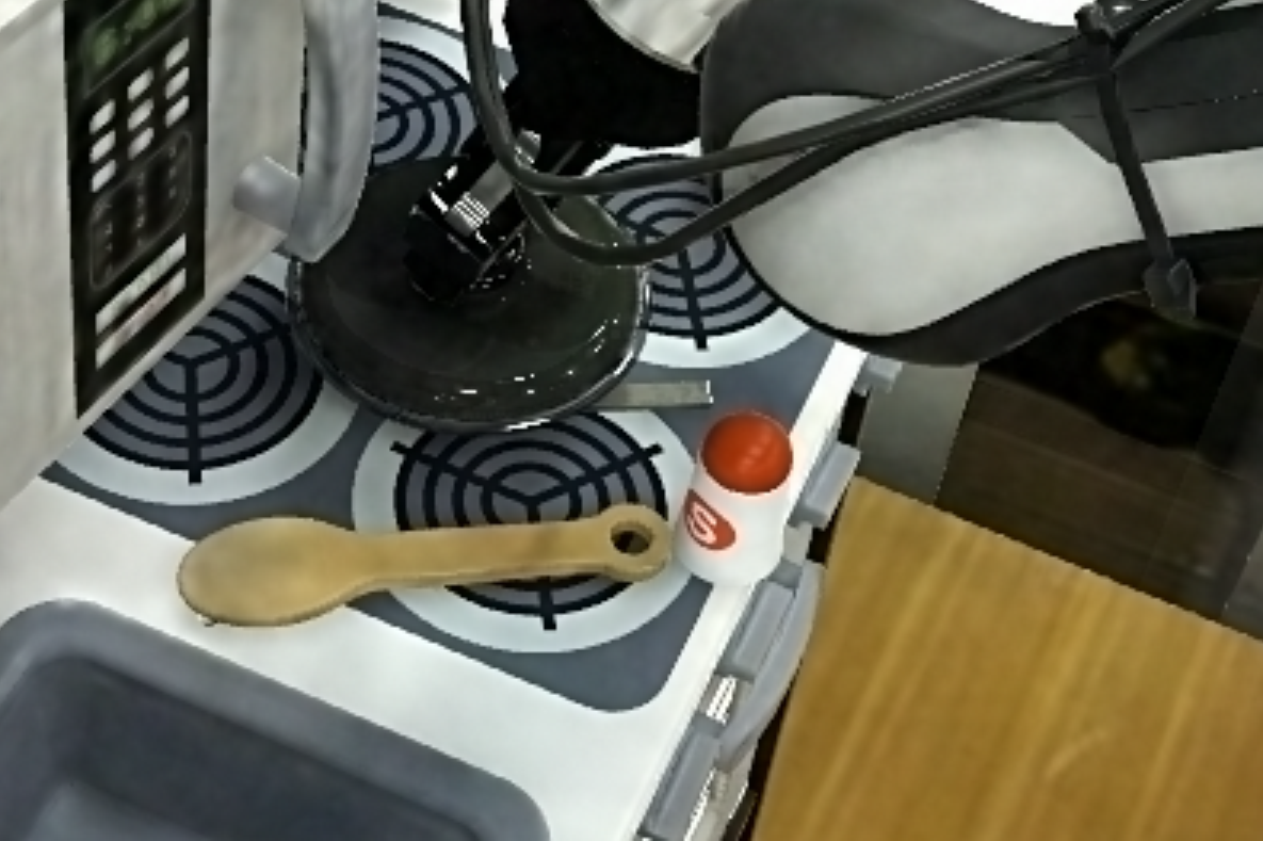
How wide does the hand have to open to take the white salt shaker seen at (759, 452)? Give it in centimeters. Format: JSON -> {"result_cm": 3.2}
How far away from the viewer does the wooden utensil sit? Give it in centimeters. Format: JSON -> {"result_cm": 88.1}
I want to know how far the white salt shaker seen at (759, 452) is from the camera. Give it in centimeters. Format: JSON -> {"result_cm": 87.5}
